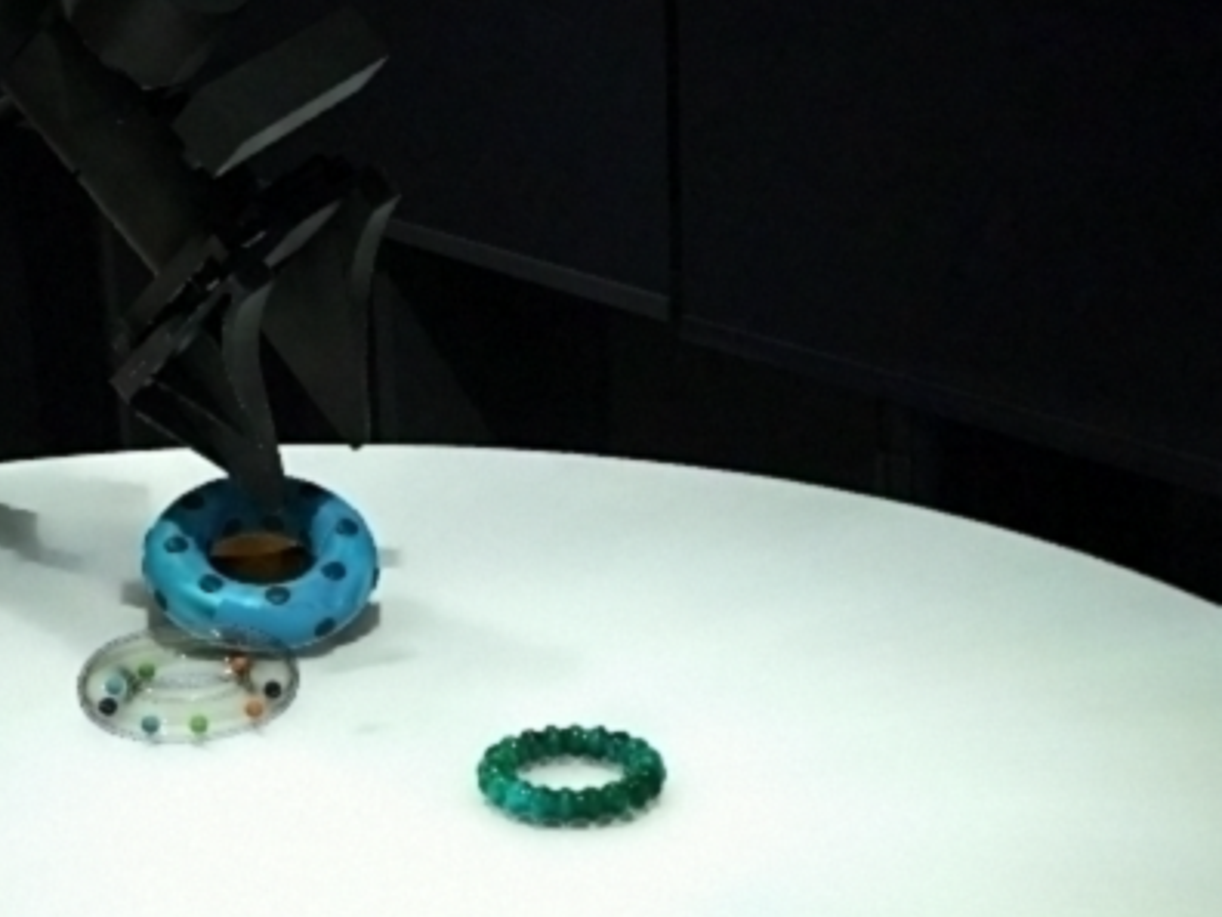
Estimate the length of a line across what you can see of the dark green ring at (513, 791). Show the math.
True size ≈ 6.4 cm
Edge pixels: (479, 773), (665, 773)
Size in pixels = 665 - 479 = 186 px
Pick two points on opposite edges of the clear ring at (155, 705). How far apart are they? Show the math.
True size ≈ 8.2 cm
Edge pixels: (77, 683), (299, 683)
Size in pixels = 299 - 77 = 222 px
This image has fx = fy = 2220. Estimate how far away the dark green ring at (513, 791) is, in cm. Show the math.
Distance = focal length · true size / size in pixels = 2220 · 6.4 / 186 = 76.4 cm
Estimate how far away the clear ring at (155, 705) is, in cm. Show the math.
Distance = focal length · true size / size in pixels = 2220 · 8.2 / 222 = 82.0 cm
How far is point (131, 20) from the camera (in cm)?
83.0
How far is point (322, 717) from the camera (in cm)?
83.4
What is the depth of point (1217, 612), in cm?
90.9
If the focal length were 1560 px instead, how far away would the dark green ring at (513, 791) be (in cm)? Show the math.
Distance = focal length · true size / size in pixels = 1560 · 6.4 / 186 = 53.7 cm
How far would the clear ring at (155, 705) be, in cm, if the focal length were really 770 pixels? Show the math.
Distance = focal length · true size / size in pixels = 770 · 8.2 / 222 = 28.4 cm
